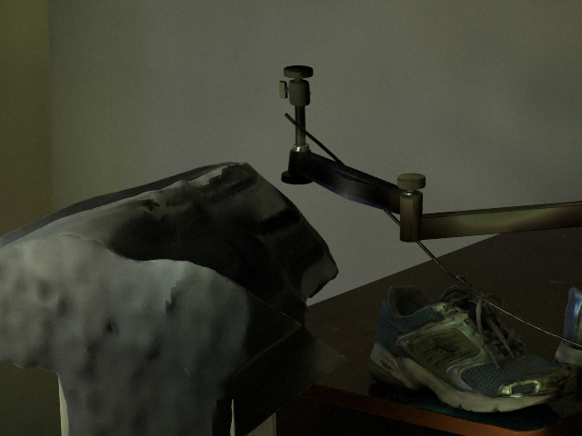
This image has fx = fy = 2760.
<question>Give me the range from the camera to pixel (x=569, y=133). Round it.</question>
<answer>The depth is 4.0 metres.</answer>
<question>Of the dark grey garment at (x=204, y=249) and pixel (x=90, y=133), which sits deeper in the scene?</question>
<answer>pixel (x=90, y=133)</answer>
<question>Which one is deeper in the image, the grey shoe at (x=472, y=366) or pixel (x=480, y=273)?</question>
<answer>Pixel (x=480, y=273) lies farther out.</answer>
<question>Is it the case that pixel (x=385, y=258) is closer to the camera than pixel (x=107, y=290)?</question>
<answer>Nope</answer>
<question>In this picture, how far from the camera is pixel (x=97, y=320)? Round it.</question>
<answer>2.7 metres.</answer>
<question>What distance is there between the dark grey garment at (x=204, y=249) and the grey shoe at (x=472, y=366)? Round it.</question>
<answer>That's roughly 0.4 metres.</answer>
